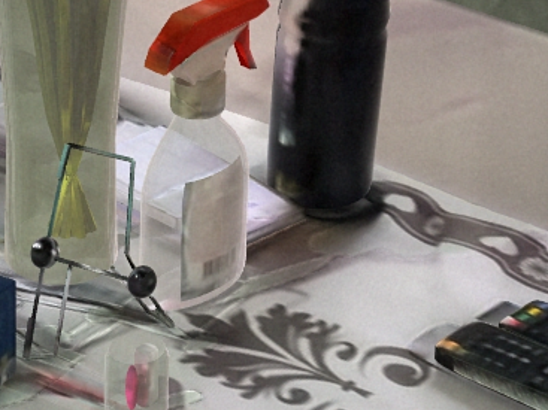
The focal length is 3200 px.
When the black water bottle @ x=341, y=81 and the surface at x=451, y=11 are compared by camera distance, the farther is the surface at x=451, y=11.
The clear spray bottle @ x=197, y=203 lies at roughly 196 centimeters from the camera.
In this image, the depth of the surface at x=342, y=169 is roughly 209 centimeters.
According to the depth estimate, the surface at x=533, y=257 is 206 centimeters from the camera.
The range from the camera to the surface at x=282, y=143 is 209 centimeters.
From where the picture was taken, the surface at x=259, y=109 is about 223 centimeters away.
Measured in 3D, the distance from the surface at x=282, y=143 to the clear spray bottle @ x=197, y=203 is 15 centimeters.
